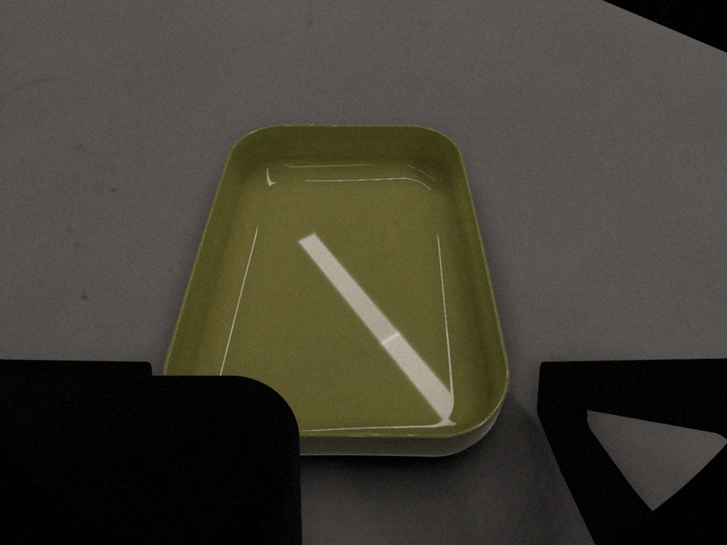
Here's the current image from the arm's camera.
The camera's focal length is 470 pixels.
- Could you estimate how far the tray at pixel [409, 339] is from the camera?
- 14.0 centimeters
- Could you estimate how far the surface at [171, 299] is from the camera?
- 15.1 centimeters
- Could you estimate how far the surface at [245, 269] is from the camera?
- 15.7 centimeters
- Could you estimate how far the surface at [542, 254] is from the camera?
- 16.5 centimeters
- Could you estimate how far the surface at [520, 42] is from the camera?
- 27.2 centimeters
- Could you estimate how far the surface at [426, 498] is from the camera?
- 11.3 centimeters
